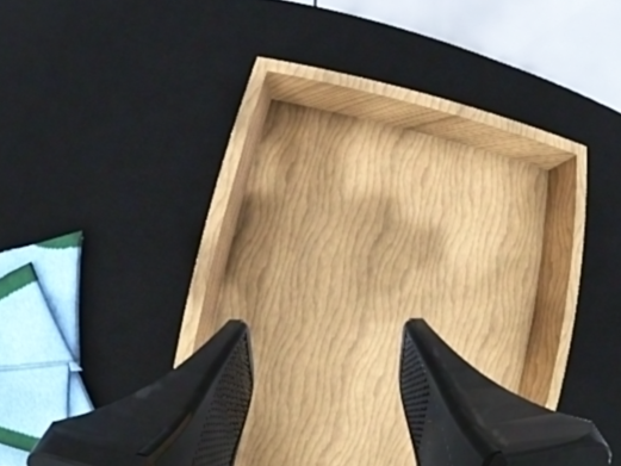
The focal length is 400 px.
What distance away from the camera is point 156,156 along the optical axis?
241mm

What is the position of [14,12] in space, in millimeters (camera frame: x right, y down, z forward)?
(-278, -196, 260)

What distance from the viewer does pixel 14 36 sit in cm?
25.6

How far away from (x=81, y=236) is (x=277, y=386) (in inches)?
5.95

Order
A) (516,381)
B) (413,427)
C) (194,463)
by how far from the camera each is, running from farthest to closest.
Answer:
(516,381)
(413,427)
(194,463)

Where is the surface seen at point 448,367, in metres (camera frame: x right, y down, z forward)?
(0.030, 0.030, 0.080)

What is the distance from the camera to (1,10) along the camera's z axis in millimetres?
260

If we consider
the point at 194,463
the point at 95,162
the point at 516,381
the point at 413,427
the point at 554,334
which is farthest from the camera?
the point at 95,162

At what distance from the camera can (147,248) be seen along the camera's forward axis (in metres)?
0.233

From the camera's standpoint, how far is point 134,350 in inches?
8.82

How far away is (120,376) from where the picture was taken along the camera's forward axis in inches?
8.72

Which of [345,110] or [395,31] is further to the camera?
[395,31]

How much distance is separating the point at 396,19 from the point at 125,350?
285 millimetres

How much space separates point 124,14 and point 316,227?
0.224m

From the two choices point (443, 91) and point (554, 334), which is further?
point (443, 91)

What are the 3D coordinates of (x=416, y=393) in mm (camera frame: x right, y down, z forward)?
(26, 41, 94)

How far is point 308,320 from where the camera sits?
0.224m

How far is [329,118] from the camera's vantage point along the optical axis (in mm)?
241

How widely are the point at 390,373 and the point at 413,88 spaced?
0.183 meters

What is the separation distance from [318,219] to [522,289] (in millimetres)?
136

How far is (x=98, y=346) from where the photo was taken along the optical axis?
0.734 ft

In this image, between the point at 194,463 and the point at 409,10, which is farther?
the point at 409,10

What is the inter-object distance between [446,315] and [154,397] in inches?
7.58
